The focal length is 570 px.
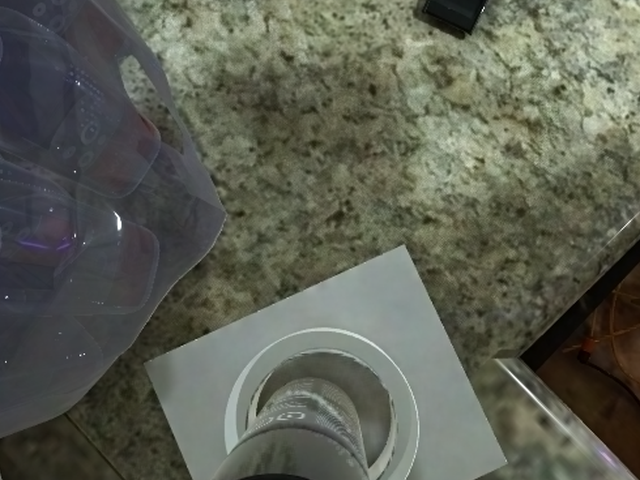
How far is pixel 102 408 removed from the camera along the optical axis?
38.5 cm

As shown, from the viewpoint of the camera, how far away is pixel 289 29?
411 millimetres

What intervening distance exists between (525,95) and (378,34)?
4.46 inches

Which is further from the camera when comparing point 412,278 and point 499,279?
point 499,279

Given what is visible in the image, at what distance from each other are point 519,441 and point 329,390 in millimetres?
177

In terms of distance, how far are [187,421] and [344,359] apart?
9.4 cm

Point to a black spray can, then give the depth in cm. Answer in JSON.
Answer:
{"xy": [306, 399], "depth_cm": 22.7}

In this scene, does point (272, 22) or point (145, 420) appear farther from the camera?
point (272, 22)

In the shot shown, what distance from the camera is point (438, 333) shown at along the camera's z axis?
0.317 metres

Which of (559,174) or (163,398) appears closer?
(163,398)

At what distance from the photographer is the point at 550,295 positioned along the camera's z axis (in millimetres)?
381

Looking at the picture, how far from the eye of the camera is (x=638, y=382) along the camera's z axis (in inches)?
46.53

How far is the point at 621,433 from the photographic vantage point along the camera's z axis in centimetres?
117.6

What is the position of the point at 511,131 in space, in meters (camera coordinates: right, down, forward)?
(0.134, -0.076, 0.396)

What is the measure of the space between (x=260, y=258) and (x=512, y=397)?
195 mm

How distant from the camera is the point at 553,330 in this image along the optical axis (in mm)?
1115

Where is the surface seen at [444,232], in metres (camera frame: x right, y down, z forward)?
(0.086, -0.005, 0.389)

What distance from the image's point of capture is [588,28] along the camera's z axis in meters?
0.402
